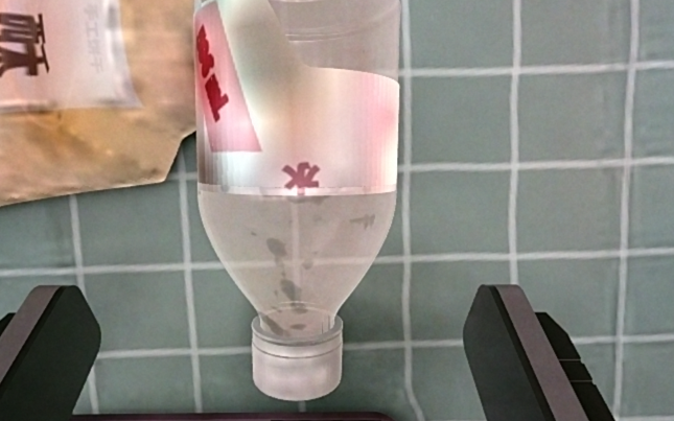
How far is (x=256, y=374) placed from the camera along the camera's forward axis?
14.0cm

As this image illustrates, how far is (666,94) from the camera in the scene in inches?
7.08

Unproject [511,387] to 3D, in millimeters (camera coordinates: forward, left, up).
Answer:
(77, -31, -32)

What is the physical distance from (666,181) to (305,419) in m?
0.182

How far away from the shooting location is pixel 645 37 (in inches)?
6.95

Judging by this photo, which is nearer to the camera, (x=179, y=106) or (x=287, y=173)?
(x=287, y=173)

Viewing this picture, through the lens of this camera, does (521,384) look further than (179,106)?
No

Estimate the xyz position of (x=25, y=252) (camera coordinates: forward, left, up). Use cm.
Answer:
(17.1, 13.4, -1.8)

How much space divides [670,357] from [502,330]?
166 millimetres

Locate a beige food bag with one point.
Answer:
(44, 64)

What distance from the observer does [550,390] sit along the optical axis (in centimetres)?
7.1

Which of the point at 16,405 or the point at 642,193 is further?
the point at 642,193

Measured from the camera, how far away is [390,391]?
188mm

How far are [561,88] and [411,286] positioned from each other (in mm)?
102

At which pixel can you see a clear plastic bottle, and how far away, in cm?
(294,37), 10.5 cm

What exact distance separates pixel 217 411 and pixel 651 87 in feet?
0.750

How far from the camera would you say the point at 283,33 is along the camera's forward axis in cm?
10.4

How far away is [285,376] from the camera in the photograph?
0.133m

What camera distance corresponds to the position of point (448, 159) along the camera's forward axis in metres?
0.178
